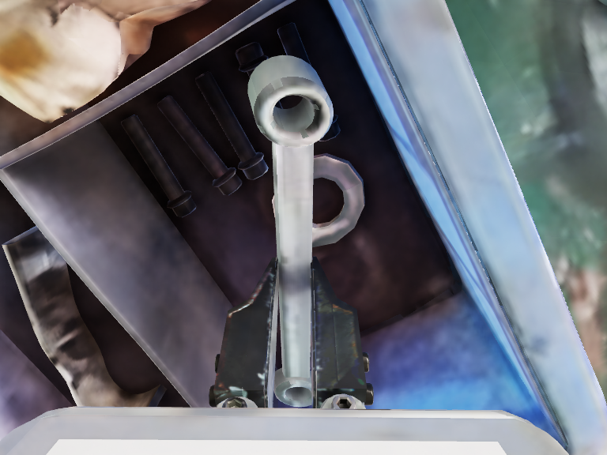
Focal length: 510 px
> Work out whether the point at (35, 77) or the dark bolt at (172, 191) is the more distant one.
dark bolt at (172, 191)
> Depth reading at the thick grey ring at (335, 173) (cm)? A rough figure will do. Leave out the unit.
21
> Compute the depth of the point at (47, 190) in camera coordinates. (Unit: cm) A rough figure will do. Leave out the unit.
15
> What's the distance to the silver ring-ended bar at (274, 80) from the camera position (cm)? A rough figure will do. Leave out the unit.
12
